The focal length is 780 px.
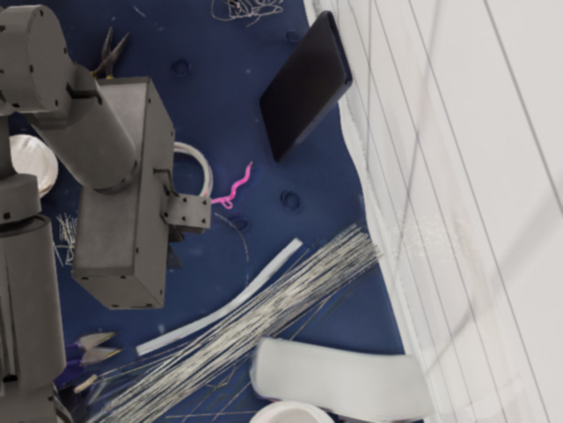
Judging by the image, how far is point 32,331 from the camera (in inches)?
17.54

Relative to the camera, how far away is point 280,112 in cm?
80.3

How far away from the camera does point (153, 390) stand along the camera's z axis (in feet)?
2.52

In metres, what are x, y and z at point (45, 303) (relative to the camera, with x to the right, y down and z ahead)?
(-0.136, 0.053, 0.452)

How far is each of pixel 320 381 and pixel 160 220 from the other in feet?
0.82

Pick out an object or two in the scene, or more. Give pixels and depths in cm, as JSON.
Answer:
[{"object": "purple thread snips", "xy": [97, 357], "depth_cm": 77.9}, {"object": "black phone", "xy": [302, 93], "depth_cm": 75.9}, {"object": "white ring", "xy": [177, 146], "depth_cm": 83.1}, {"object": "white strip", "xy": [286, 255], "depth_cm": 78.7}, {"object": "pink wavy strand", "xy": [223, 200], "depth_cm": 81.7}]

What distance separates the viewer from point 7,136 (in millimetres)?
461

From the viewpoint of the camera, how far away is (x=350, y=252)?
787 millimetres

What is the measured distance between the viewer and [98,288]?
1.820 feet

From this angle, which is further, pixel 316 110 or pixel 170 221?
pixel 316 110

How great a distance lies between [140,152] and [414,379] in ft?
1.13

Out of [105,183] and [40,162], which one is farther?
[40,162]

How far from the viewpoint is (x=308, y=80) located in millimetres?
746

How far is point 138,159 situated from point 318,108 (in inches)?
8.98

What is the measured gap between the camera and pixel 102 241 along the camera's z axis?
1.766 feet

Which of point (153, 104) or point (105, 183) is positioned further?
point (153, 104)

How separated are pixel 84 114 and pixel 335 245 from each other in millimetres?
387

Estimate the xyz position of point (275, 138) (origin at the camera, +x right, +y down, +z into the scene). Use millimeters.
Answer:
(-6, -76, 816)
